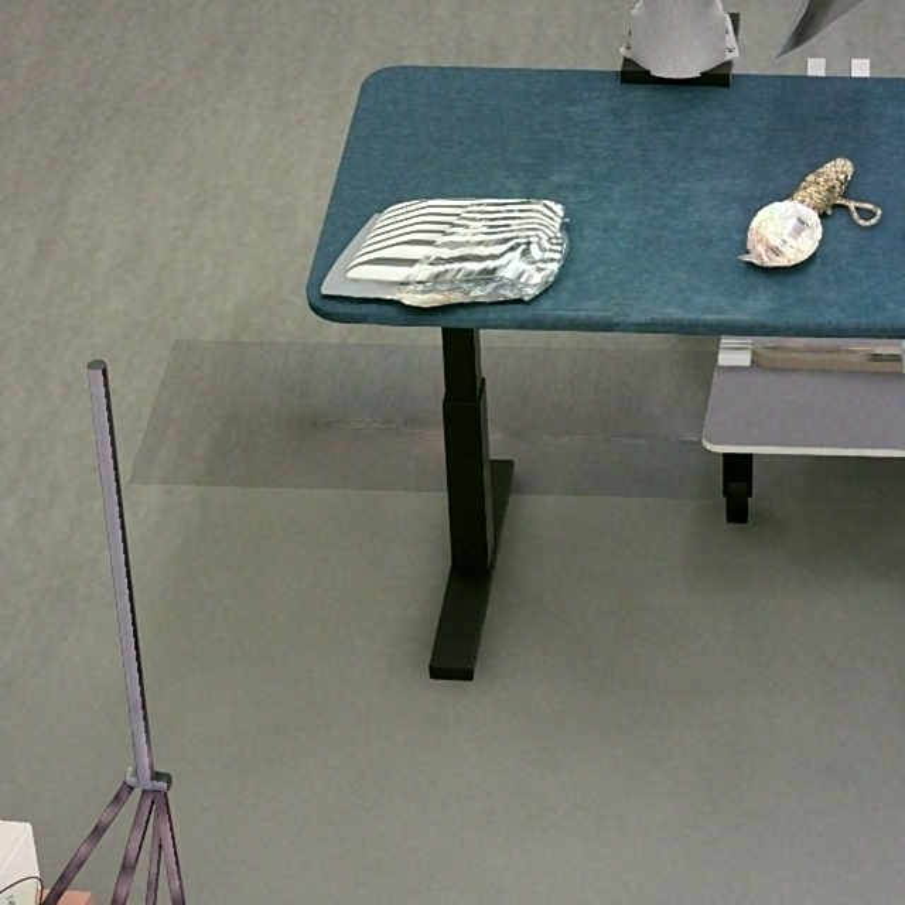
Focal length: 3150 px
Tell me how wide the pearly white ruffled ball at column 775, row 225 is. Somewhere near 0.3 feet.
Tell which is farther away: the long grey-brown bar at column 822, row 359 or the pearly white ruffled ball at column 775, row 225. The long grey-brown bar is deeper.
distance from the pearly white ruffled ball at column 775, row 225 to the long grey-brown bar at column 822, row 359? I get 2.7 feet.
